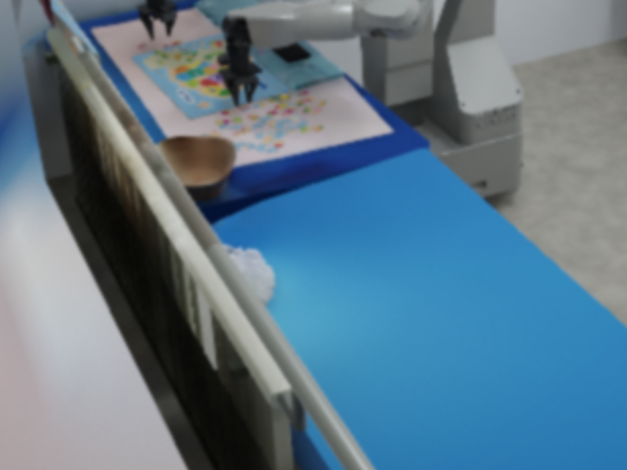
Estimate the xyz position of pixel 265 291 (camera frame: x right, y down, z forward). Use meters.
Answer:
(-0.100, 0.119, 2.719)

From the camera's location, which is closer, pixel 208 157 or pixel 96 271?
pixel 208 157

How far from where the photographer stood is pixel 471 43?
384.3 centimetres

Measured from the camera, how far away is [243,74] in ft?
11.134

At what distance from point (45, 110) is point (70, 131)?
48.7 centimetres

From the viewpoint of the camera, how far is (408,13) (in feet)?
10.425

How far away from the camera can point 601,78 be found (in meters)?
4.654

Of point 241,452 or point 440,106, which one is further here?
point 440,106

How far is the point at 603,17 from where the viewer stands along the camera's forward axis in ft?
15.852

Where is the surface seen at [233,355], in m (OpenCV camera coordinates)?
(-0.153, 0.228, 2.469)

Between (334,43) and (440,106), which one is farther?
(334,43)

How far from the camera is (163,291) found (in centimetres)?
296.8

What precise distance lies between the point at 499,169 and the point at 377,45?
52.6 centimetres

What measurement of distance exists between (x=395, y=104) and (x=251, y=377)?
163.6 centimetres

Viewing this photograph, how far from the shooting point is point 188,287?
106.27 inches

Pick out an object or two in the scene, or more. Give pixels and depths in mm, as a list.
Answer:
- map puzzle board (182,80): 3632 mm

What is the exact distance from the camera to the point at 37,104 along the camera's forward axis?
4.108 meters

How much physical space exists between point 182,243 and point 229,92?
98.1 cm
